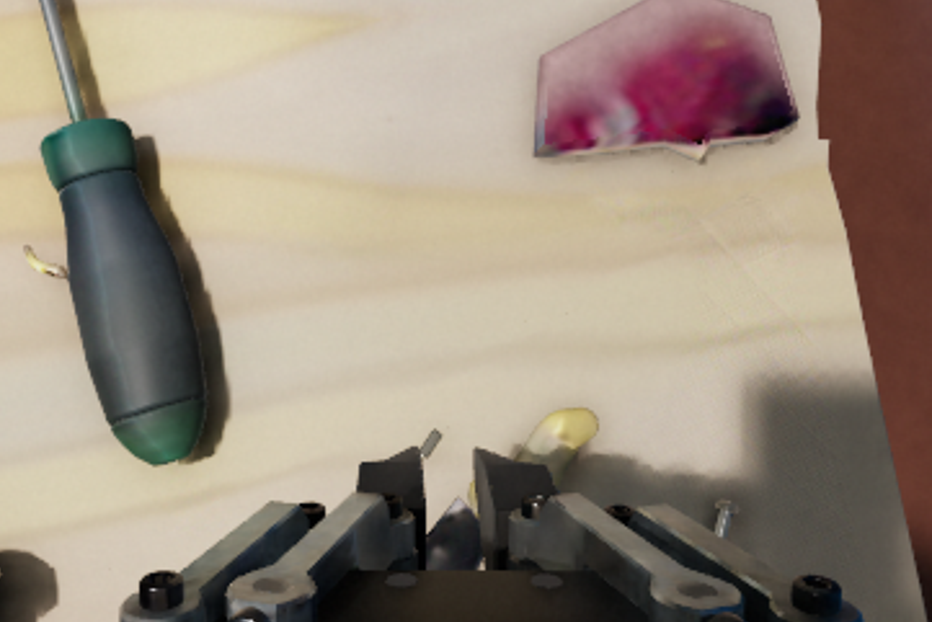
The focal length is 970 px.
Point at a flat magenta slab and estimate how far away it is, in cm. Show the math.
Position in the image: (713, 63)
Edges: (537, 67), (786, 75)
Span in pixels = sqrt((786 - 537)^2 + (75 - 67)^2) = 249 px
Physical span ≈ 8.4 cm
Distance = focal length * physical span / span in pixels = 970 * 8.4 / 249 = 32.7 cm
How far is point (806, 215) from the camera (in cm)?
33.4
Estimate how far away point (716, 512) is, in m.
0.318
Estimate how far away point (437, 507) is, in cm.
32.1
